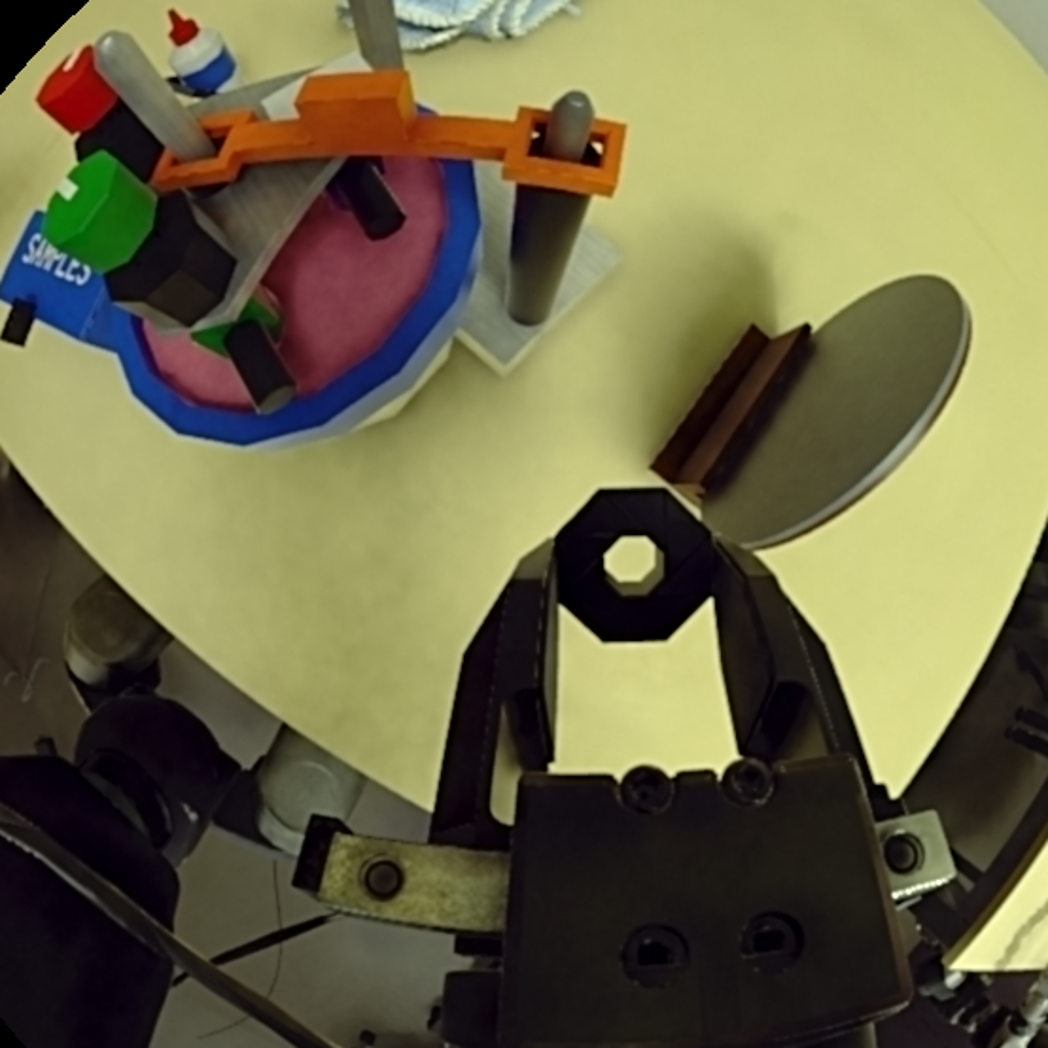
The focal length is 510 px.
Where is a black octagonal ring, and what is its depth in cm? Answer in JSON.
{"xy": [593, 526], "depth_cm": 10.8}
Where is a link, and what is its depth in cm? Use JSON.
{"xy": [331, 99], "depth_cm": 7.1}
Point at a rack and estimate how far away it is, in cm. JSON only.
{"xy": [710, 419], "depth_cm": 25.5}
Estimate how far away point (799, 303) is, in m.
0.261
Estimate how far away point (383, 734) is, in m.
0.251
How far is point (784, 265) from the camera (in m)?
0.257
